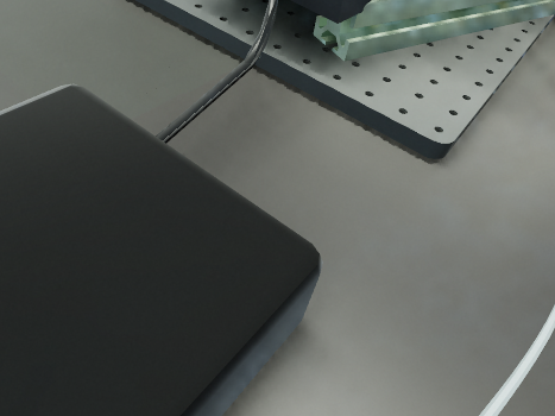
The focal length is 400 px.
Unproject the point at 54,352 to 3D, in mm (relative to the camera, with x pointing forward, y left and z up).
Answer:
(101, 58, -38)

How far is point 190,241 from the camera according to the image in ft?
0.427

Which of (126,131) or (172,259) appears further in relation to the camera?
(126,131)

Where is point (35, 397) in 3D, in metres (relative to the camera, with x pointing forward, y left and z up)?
(0.093, 0.059, -0.047)

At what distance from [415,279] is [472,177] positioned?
0.095m

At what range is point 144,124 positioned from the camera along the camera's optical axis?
247 mm

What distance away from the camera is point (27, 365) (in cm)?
9.8

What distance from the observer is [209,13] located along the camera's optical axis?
1.038 ft

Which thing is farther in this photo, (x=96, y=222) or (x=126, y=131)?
(x=126, y=131)

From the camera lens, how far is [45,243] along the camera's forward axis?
12.3 cm

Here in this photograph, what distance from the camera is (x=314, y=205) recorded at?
21.9 centimetres

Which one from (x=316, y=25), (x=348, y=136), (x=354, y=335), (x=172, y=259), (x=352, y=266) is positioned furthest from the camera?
(x=316, y=25)

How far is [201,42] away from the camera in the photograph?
319 millimetres

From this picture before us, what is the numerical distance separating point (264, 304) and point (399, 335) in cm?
8.3

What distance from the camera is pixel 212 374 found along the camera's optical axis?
104 millimetres

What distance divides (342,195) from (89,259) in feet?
0.470

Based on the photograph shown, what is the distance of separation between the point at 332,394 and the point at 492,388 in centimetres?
7.0

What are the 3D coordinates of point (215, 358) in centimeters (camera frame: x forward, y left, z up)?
(10.6, 1.7, -4.2)

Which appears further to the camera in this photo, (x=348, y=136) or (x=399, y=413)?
(x=348, y=136)

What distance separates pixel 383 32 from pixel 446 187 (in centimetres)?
13.0

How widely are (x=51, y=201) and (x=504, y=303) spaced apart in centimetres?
20.0

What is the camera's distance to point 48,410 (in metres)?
0.092

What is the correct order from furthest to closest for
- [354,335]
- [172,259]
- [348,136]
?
[348,136] → [354,335] → [172,259]
